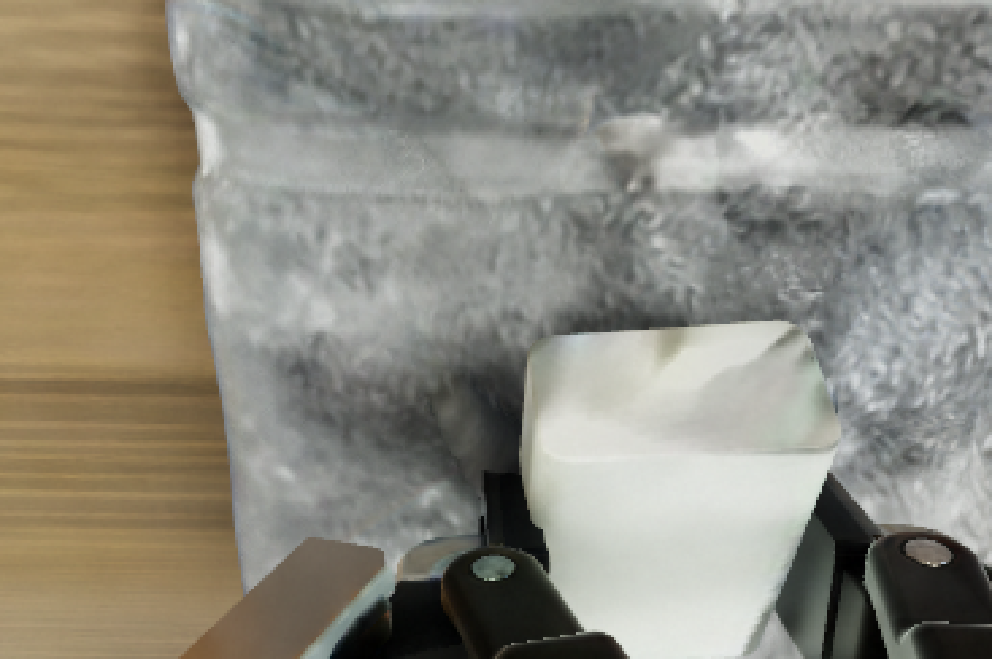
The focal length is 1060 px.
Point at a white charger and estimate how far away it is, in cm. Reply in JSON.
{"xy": [709, 482], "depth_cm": 13.0}
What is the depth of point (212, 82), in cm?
14.5
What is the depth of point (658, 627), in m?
0.155
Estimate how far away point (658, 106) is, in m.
0.153
